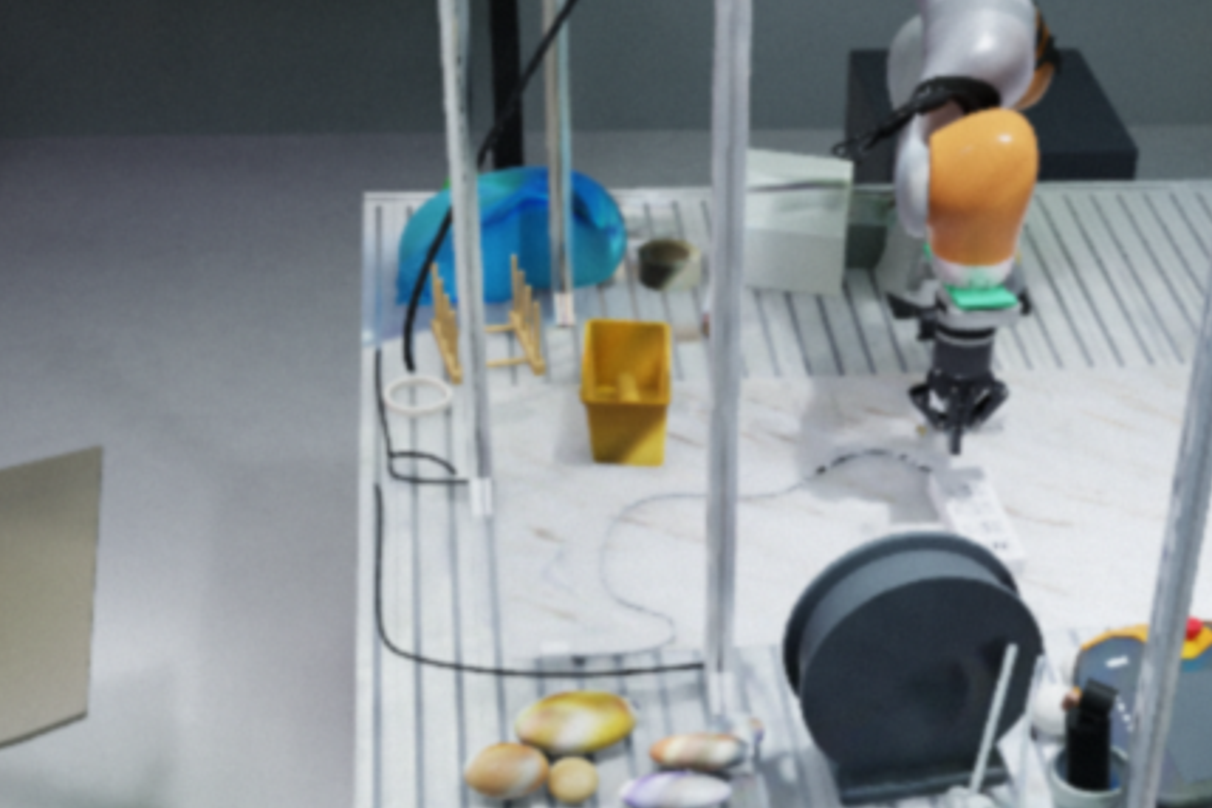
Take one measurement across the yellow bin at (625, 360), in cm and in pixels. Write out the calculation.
Physical size: about 12.1 cm
Edge pixels: (579, 392), (671, 392)
Apparent size = 671 - 579 = 92 px
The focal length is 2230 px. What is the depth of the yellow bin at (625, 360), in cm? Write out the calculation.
Depth = focal length * physical size / apparent size = 2230 * 12.1 / 92 = 293.3 cm
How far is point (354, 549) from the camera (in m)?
3.979
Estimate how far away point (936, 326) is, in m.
2.596
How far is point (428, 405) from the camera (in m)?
2.973
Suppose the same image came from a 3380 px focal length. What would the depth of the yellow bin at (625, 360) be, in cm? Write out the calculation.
Depth = focal length * physical size / apparent size = 3380 * 12.1 / 92 = 444.5 cm
